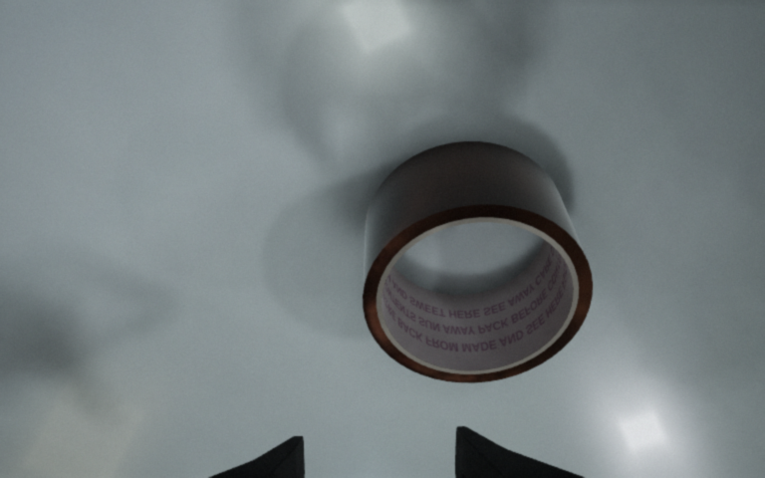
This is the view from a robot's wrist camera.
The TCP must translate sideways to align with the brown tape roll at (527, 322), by 0.061 meters right.
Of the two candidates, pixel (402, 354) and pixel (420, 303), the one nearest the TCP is pixel (402, 354).
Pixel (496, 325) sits 0.116 meters from the gripper's fingertips.
